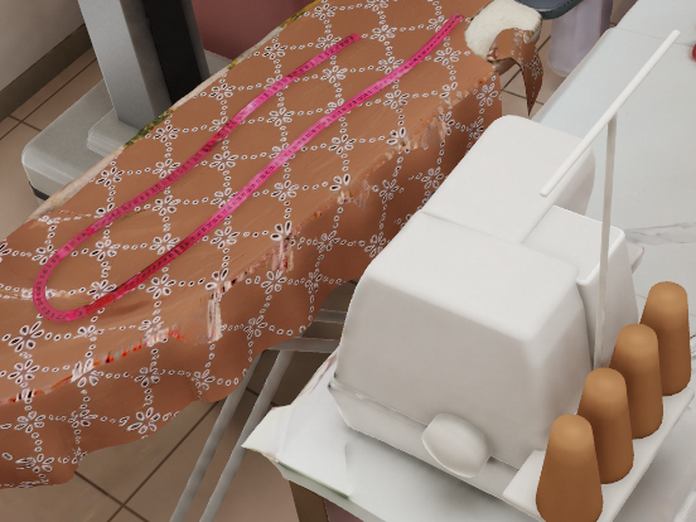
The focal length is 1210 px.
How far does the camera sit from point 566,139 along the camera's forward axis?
110.5cm

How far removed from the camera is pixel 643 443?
105.0 centimetres

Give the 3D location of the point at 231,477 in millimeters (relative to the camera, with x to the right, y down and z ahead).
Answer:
(-193, 358, 2001)

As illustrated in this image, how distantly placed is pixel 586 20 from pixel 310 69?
3.853 feet

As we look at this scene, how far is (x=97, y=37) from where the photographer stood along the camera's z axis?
7.838 ft

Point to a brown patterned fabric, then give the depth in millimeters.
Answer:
[47,421], 1493 millimeters

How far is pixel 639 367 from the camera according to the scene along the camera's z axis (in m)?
0.994

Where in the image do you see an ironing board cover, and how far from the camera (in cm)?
(51, 201), 166.7 cm

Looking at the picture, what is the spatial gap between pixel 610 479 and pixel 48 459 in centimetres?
78.4

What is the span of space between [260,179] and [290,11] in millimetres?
1101

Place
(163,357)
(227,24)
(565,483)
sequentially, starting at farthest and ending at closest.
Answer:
(227,24), (163,357), (565,483)

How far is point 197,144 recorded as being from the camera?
168.6 cm

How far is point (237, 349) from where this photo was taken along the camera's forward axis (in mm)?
1581

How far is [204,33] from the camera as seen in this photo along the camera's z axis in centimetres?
287.9

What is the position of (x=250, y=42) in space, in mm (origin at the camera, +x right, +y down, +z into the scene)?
(-226, -508, 2793)

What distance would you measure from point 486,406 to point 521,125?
10.28 inches

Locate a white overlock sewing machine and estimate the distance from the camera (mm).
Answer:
[532,378], 994 mm

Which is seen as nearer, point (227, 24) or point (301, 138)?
point (301, 138)

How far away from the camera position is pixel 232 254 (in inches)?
60.95

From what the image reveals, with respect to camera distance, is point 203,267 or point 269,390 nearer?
point 203,267
